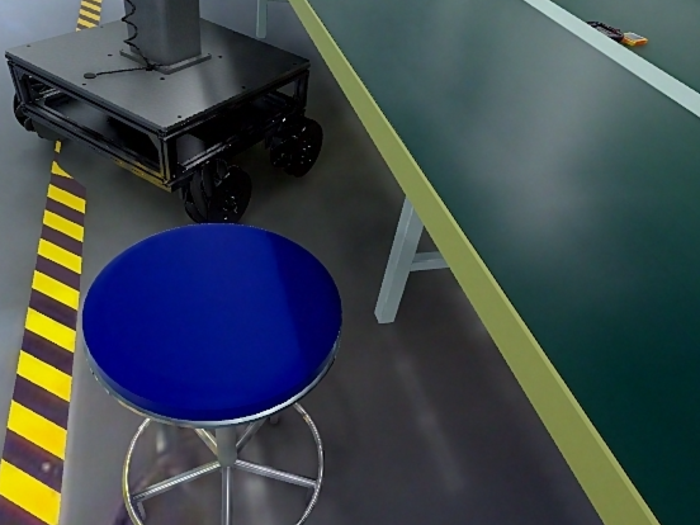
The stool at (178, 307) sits 0.582 m from the camera.
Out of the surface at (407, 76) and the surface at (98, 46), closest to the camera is the surface at (407, 76).
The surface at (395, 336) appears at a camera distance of 1.246 m.
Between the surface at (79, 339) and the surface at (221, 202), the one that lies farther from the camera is the surface at (221, 202).
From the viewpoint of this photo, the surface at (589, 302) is 0.263 m away.
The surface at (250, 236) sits 0.691 m from the camera.
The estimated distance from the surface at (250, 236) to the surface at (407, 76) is 0.329 m.
